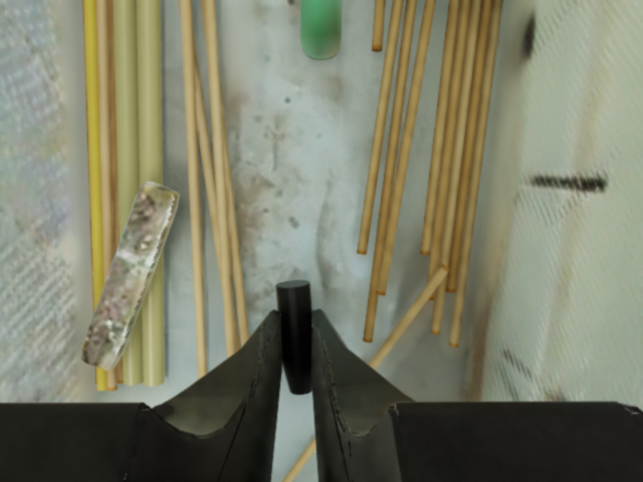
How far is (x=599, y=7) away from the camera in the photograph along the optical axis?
10.5 centimetres

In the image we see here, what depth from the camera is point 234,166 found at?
161mm

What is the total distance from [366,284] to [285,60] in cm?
7.9

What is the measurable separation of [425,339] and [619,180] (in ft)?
0.29

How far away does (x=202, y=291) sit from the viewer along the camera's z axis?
16.4cm

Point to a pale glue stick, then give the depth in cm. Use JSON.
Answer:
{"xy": [150, 118], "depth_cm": 15.2}

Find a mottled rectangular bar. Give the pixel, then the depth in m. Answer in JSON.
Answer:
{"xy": [144, 255], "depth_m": 0.149}

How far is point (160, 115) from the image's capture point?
15.5cm

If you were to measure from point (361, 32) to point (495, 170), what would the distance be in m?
0.06

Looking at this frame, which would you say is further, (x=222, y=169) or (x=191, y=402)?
(x=222, y=169)

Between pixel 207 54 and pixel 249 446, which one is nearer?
pixel 249 446

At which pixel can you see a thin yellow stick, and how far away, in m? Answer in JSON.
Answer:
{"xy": [88, 24], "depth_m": 0.149}

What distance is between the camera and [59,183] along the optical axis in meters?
0.15

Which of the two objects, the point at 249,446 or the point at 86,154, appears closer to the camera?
the point at 249,446

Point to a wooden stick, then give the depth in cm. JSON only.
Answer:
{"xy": [395, 24], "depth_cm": 15.1}

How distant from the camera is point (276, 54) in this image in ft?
0.51

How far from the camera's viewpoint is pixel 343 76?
0.514 feet

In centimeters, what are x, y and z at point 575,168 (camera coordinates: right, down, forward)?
(5.9, -1.7, 11.2)

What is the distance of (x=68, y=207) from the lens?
151mm

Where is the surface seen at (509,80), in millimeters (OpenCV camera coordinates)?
(57, -49, 147)
